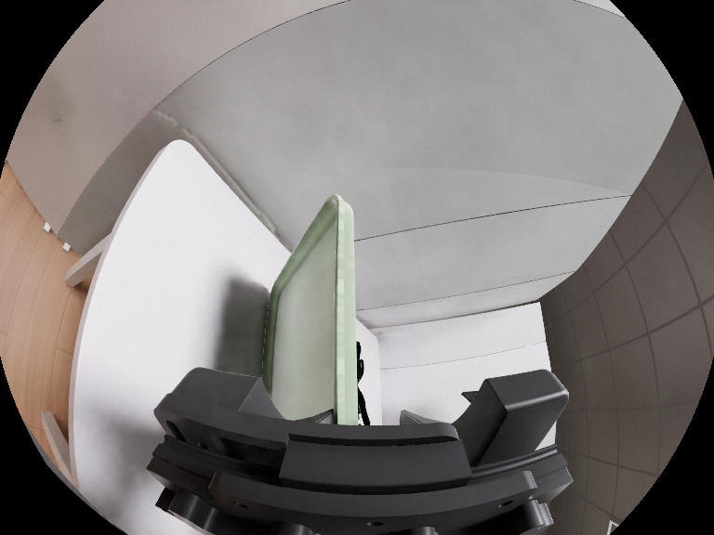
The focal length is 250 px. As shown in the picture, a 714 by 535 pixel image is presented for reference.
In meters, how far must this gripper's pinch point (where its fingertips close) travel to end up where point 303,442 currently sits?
0.125

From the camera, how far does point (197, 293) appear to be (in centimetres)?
25.2

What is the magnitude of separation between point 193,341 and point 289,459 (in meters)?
0.269

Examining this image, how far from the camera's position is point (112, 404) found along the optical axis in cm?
11.7

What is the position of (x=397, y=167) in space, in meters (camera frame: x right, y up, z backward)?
(0.060, 0.149, -0.355)

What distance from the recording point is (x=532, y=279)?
28.22 inches

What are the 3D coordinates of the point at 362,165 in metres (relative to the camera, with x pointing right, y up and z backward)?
(0.007, 0.149, -0.351)

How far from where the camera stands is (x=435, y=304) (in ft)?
2.894

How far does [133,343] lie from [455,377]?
1192 millimetres

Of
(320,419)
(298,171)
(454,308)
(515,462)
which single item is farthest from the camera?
(454,308)

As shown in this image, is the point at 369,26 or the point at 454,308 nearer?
the point at 369,26

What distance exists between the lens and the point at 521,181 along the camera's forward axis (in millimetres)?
366

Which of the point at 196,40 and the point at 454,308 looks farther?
the point at 454,308

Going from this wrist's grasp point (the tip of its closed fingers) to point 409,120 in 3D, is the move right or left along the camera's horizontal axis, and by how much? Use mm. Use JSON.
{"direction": "right", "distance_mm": 60}

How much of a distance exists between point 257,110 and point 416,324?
1.125 meters

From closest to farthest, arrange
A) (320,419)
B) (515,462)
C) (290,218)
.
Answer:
(515,462) → (320,419) → (290,218)

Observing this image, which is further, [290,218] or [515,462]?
[290,218]

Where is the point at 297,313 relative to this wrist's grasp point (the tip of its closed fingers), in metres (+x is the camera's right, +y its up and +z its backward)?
(-0.073, 0.041, -0.134)

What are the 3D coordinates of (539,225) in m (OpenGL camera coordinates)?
(0.416, 0.096, -0.468)

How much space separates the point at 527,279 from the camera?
2.340 ft

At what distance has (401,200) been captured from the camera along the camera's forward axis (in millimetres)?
414

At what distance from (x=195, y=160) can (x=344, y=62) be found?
0.717ft

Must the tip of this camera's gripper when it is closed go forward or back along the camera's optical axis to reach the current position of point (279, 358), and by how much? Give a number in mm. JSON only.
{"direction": "forward", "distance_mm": 171}

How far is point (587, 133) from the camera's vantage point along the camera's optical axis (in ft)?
0.813

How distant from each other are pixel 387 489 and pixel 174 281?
0.278m

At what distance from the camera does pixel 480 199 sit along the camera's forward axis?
0.409m

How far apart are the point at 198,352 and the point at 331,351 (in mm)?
172
